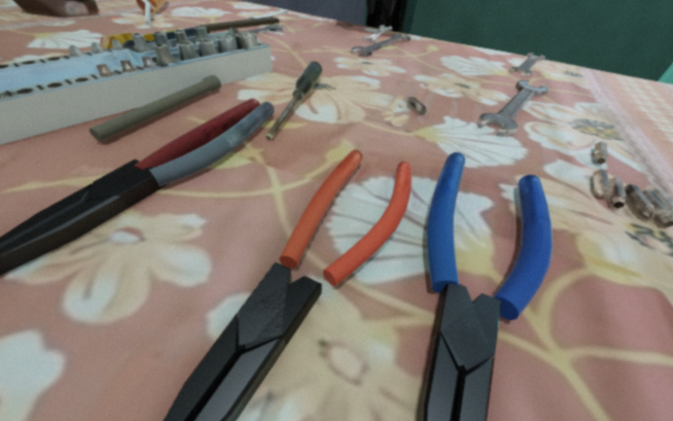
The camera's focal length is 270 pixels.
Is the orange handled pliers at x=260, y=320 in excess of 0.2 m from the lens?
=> Nope
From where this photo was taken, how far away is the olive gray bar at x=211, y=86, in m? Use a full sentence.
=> The depth of the olive gray bar at x=211, y=86 is 0.219 m.
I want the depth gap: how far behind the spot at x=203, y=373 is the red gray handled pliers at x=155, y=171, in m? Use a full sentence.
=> The red gray handled pliers at x=155, y=171 are farther from the camera than the spot at x=203, y=373 by 0.061 m.
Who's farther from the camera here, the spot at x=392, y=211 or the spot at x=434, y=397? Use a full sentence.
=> Between the spot at x=392, y=211 and the spot at x=434, y=397, the greater distance from the camera belongs to the spot at x=392, y=211.
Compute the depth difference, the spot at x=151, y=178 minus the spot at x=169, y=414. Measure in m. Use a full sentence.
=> The depth gap between the spot at x=169, y=414 and the farther spot at x=151, y=178 is 0.066 m.
